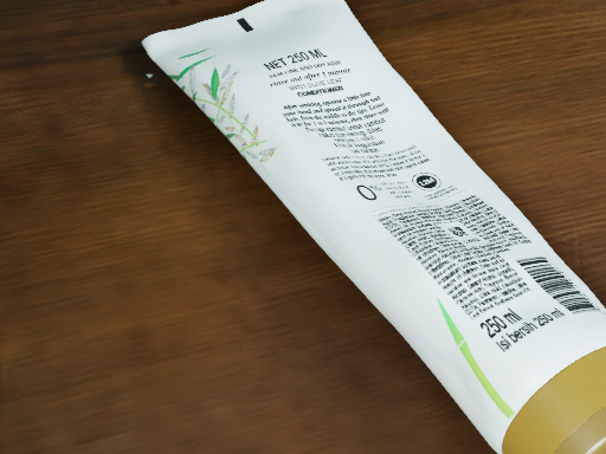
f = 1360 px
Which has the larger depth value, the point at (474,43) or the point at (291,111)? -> The point at (474,43)
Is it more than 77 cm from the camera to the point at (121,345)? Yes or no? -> No
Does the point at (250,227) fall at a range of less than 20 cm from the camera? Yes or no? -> No
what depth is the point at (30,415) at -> Approx. 37.6 cm
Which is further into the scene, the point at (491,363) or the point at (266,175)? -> The point at (266,175)
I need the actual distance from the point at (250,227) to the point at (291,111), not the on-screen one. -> Approx. 3.9 cm
